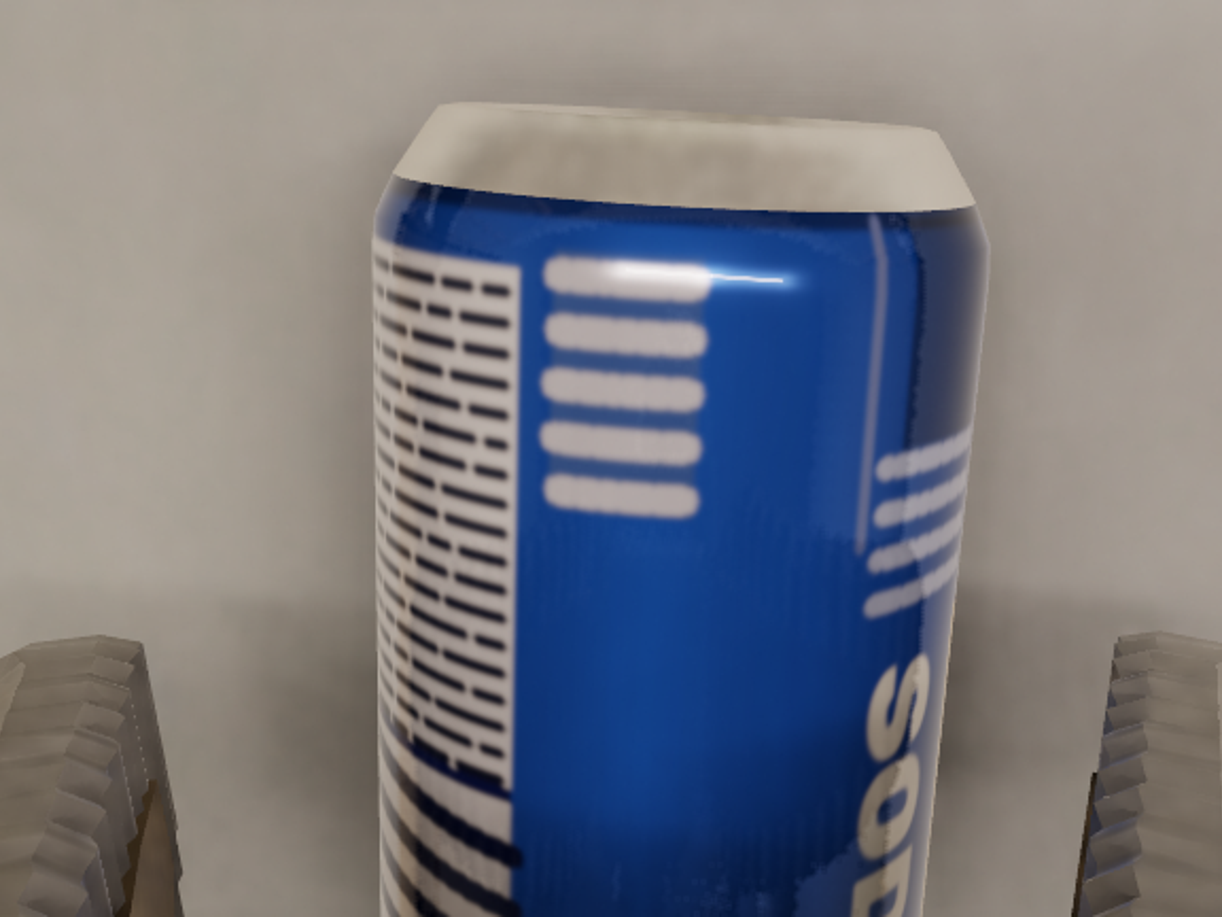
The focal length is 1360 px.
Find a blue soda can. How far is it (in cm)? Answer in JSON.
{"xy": [705, 648], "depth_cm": 12.5}
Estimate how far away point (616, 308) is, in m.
0.117
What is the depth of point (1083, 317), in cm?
18.4
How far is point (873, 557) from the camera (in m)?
0.130
